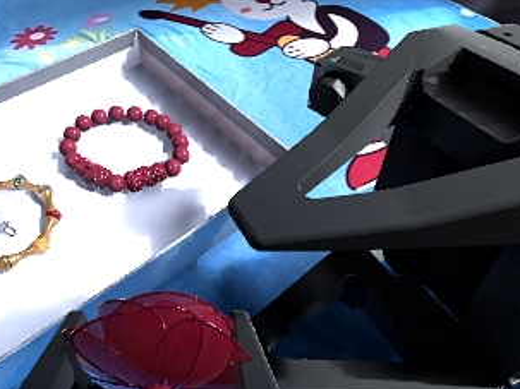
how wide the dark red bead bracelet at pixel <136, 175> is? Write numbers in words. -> eighty millimetres
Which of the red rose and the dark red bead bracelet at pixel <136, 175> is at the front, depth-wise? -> the red rose
